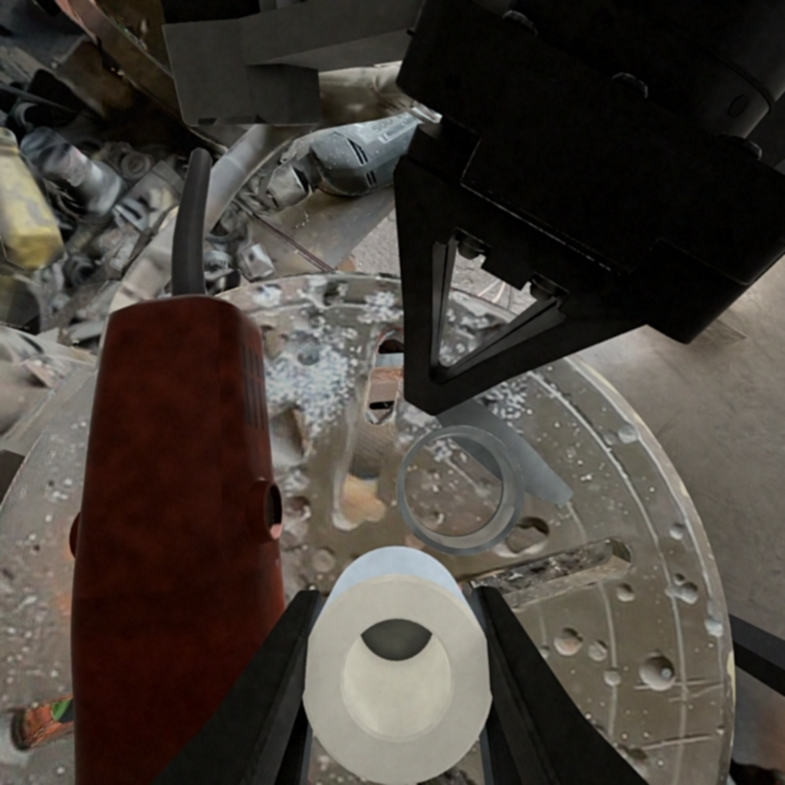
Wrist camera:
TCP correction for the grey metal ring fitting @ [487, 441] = Right: 3.0 cm and up: 0.9 cm.
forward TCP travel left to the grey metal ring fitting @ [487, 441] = 5.2 cm.
